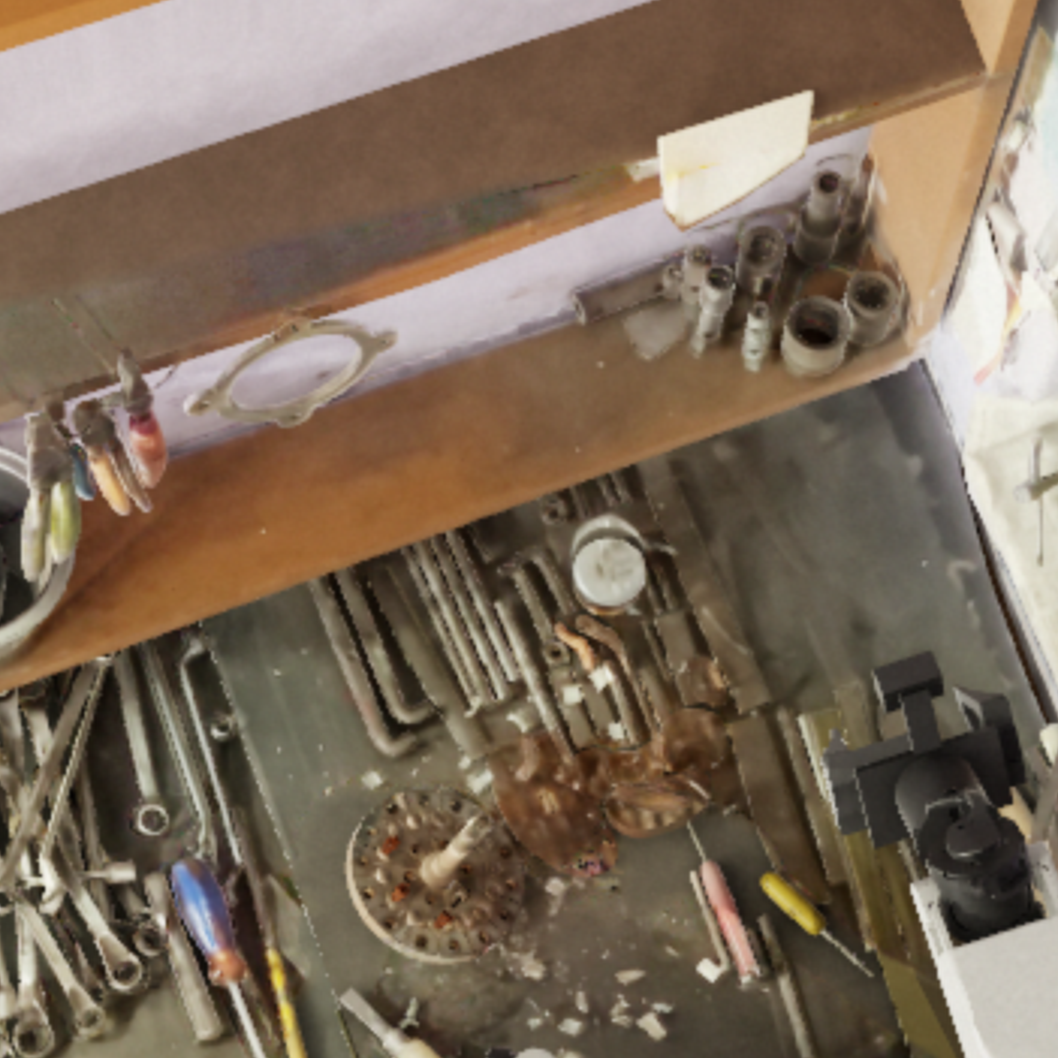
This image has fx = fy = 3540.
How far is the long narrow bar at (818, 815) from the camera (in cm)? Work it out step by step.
Physical size ≈ 14.1 cm
Endpoints: (786, 711), (839, 882)
Apparent size = √((839 − 786)² + (882 − 711)²) = 179 px
Distance = focal length × physical size / apparent size = 3540 × 14.1 / 179 = 278.8 cm
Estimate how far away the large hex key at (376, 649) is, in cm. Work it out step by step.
Physical size ≈ 13.0 cm
Endpoints: (337, 582), (418, 722)
Apparent size = √((418 − 337)² + (722 − 582)²) = 162 px
Distance = focal length × physical size / apparent size = 3540 × 13.0 / 162 = 284.1 cm
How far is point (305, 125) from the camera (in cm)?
231.0
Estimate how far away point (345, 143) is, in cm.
230.8
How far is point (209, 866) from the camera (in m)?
2.62
